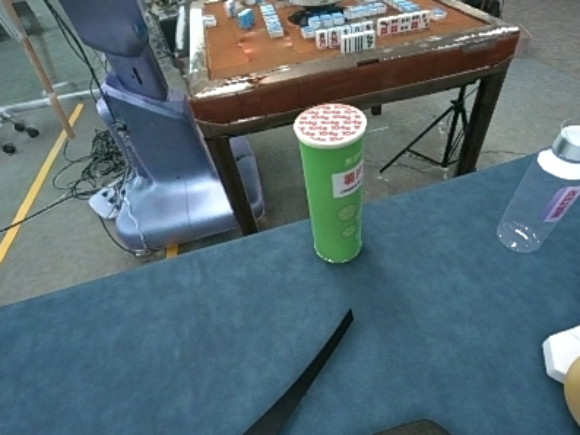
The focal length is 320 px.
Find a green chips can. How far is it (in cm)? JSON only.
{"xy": [344, 206], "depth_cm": 35.9}
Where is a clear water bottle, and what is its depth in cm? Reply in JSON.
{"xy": [525, 212], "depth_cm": 37.6}
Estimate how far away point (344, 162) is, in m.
0.31
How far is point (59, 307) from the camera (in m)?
0.43
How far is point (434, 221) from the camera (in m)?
0.48
